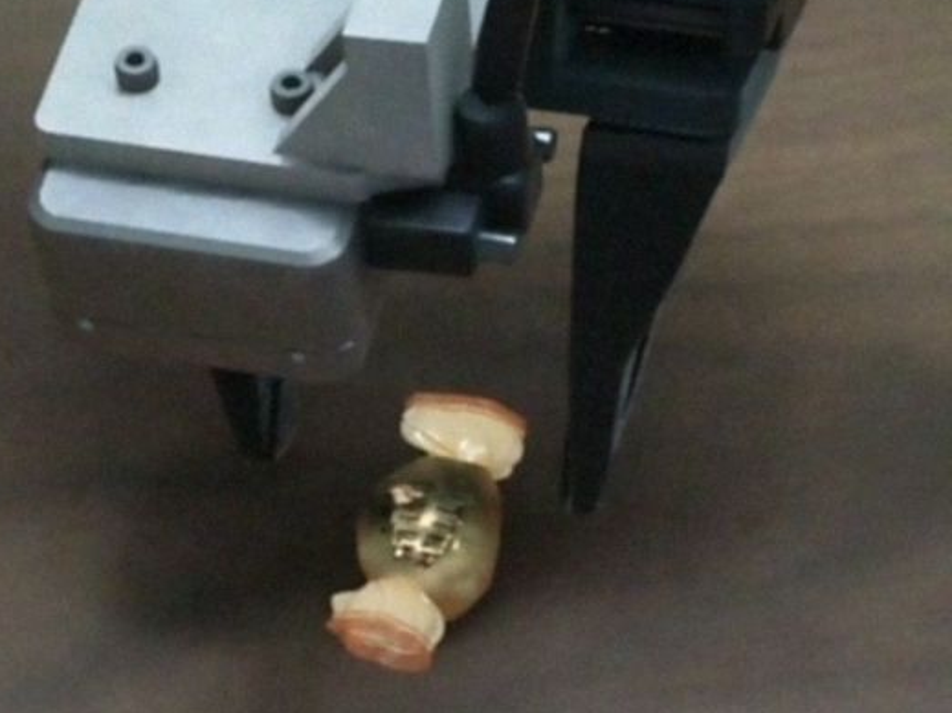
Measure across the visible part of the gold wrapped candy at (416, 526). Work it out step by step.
Physical span: about 2.1 cm
Edges: (363, 508), (496, 553)
Span in pixels = sqrt((496 - 363)^2 + (553 - 508)^2) = 140 px
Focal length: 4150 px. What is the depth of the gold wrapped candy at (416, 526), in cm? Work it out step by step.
Depth = focal length * physical span / span in pixels = 4150 * 2.1 / 140 = 62.2 cm
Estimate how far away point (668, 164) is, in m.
0.557
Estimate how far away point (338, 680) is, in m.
0.619
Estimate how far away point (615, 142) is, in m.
0.558
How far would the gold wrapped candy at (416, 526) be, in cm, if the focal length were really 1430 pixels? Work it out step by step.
Depth = focal length * physical span / span in pixels = 1430 * 2.1 / 140 = 21.4 cm
